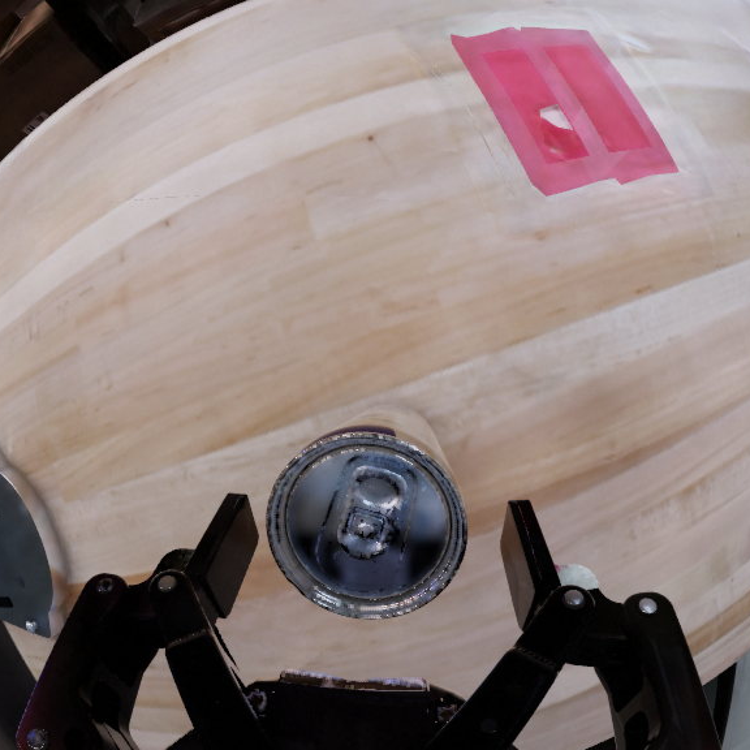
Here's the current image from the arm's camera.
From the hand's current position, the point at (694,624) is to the right.
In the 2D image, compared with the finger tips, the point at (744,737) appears lower.
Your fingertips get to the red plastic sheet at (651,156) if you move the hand 192 mm right, 155 mm up and 166 mm forward.
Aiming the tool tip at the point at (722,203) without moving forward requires 261 mm right and 131 mm up.
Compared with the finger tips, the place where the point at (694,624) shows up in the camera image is lower.
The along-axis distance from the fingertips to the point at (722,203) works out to 158 mm.
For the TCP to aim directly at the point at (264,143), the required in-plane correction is 89 mm left and 152 mm up.
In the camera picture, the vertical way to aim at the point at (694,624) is down.
